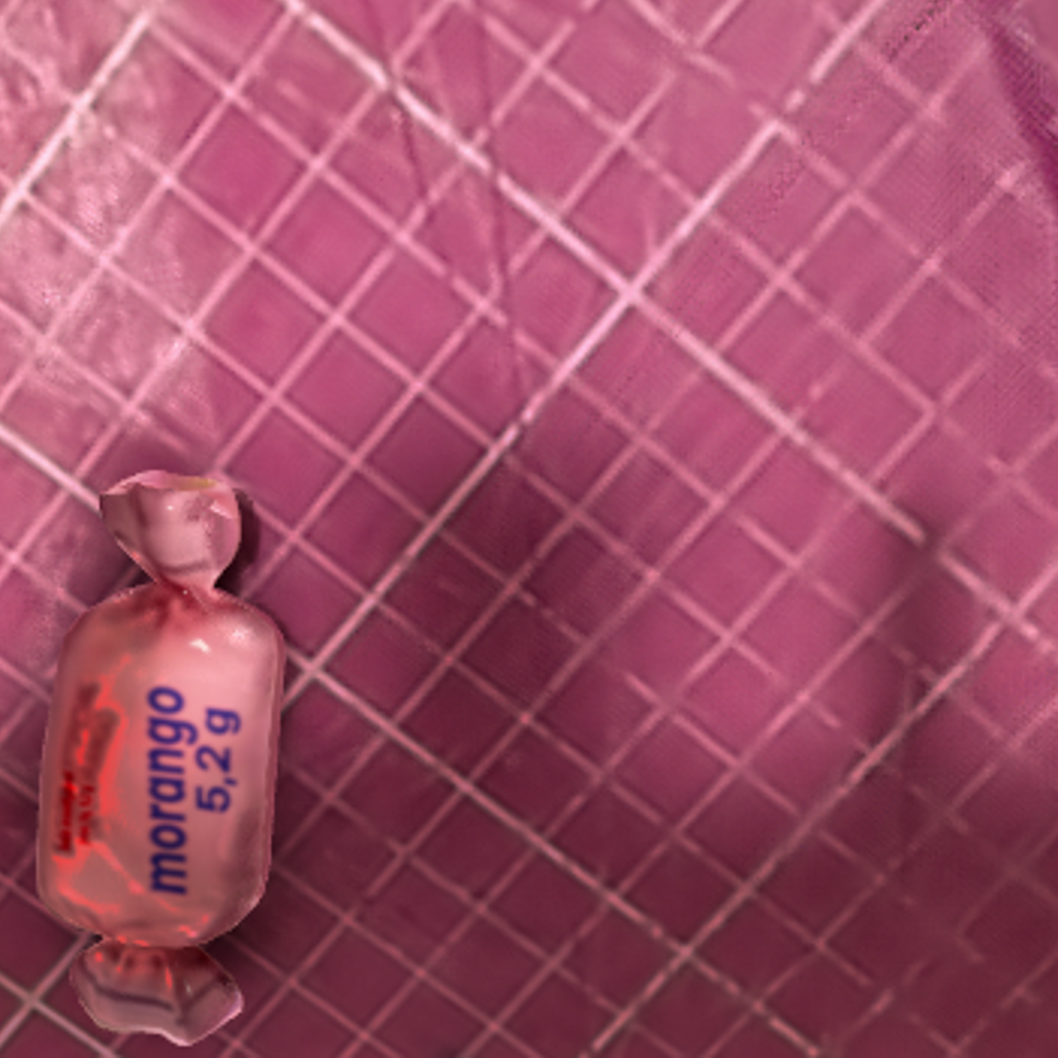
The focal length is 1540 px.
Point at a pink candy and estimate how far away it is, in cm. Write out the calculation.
Pixel: (116, 797)
Edges: (42, 748), (277, 765)
Size in the image = √((277 - 42)² + (765 - 748)²) = 236 px
Real size ≈ 2.2 cm
Distance from the camera = focal length · real size / size in the image = 1540 · 2.2 / 236 = 14.4 cm
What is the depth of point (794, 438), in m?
0.150
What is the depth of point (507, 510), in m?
0.152
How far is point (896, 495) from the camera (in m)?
0.151
